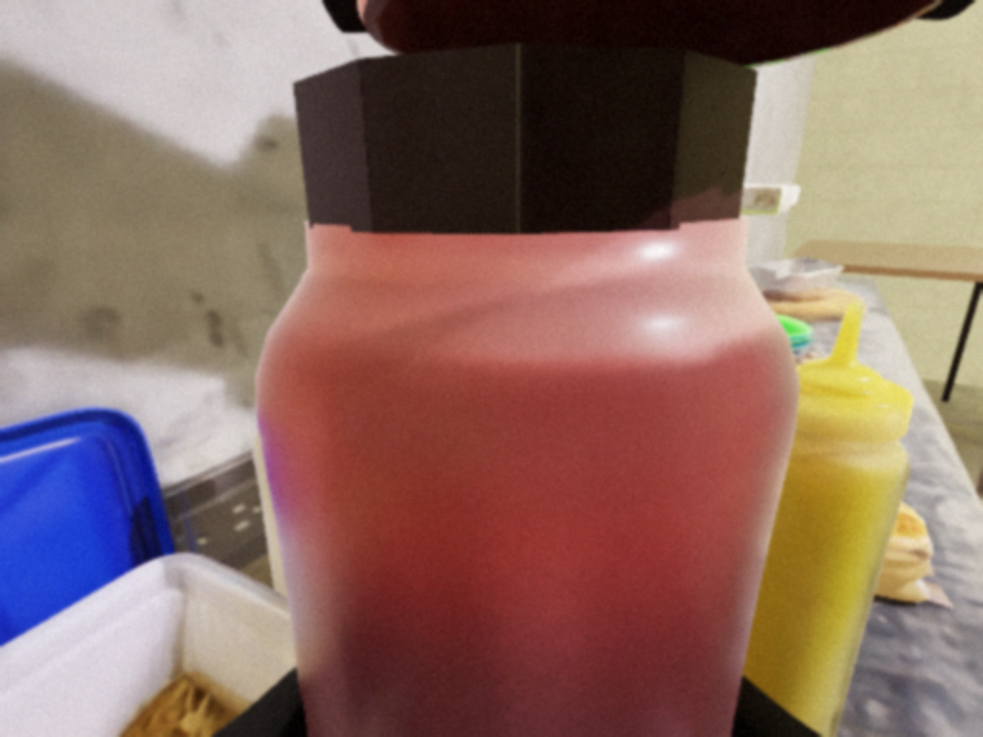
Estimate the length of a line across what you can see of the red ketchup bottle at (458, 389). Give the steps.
True size ≈ 5.4 cm
Edges: (255, 389), (800, 389)
Apparent size = 800 − 255 = 545 px
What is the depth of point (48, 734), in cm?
24.2
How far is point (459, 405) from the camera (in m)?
0.04
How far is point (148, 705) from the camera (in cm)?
27.8
